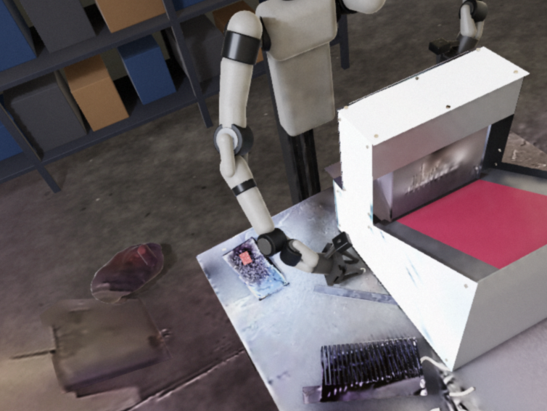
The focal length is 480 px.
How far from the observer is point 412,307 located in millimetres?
1135

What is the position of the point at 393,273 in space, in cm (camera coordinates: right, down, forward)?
(29.4, 16.6, 115.7)

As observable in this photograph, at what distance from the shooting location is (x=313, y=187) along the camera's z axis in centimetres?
190.6

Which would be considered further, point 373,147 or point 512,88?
point 512,88

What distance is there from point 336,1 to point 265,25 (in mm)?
209

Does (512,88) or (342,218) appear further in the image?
(342,218)

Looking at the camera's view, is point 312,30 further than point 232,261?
No

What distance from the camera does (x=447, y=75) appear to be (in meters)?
1.075

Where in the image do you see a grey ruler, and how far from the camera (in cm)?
[389, 298], 123.4 cm

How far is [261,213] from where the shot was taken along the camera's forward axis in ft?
4.021

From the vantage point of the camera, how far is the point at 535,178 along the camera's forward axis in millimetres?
1122

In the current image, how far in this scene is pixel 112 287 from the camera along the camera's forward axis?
2283 millimetres

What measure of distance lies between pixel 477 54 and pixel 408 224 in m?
0.414

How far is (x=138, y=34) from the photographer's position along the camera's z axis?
2641 millimetres

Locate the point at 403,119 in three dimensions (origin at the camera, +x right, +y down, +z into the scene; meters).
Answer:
(0.270, -0.178, 0.998)

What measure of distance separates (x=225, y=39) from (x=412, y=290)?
737 mm

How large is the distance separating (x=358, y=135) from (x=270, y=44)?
42.0 cm

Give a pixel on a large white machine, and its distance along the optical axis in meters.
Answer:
(427, 145), 1.053 meters

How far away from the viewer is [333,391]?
1061 mm
